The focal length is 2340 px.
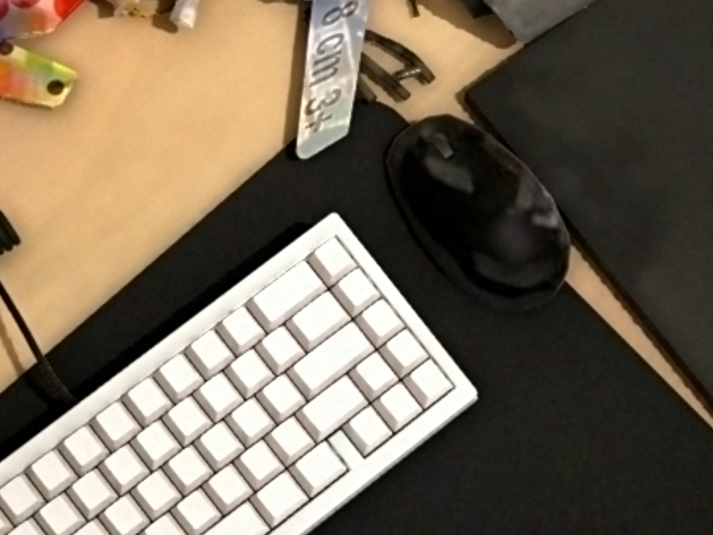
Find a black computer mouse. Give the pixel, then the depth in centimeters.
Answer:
(506, 247), 116.6 centimeters

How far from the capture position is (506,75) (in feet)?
3.99

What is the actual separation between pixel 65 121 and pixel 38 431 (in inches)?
6.55

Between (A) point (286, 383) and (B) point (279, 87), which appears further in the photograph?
(B) point (279, 87)

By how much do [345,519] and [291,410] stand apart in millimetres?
61

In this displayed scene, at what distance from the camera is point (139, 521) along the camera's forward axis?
111.6 cm

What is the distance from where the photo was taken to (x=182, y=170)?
1.21m

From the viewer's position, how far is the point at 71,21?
4.046ft

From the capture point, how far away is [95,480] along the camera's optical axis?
1117mm

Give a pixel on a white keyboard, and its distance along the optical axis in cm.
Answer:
(331, 369), 114.1 cm

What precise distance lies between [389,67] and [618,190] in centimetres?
13.8

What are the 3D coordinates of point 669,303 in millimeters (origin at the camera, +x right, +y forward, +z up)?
(158, 1179, -18)

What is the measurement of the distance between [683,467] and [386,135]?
0.23 metres

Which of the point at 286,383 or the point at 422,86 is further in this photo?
the point at 422,86

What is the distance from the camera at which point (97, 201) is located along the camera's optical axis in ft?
3.95

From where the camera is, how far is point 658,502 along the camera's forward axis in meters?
1.16

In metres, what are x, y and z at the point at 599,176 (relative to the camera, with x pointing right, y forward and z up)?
(0.125, 1.199, 0.047)

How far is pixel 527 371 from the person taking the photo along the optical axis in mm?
1177

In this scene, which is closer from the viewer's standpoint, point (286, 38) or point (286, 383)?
point (286, 383)
